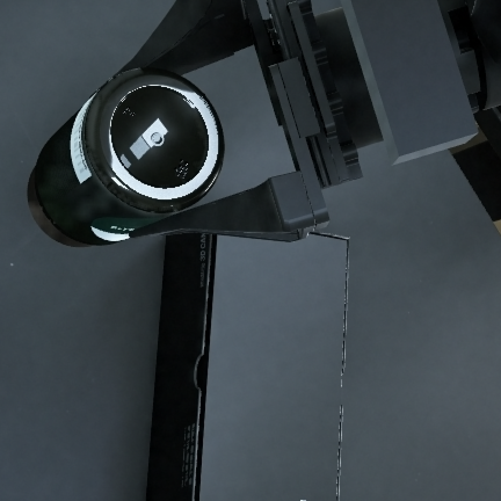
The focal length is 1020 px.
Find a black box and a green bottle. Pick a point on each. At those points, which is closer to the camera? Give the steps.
Black box: at (176, 290), depth ≈ 67.0 cm
Green bottle: at (169, 151), depth ≈ 43.5 cm
Depths: 43.5 < 67.0
Answer: green bottle
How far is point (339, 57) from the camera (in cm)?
39.0
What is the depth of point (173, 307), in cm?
67.1
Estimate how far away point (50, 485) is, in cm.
64.6
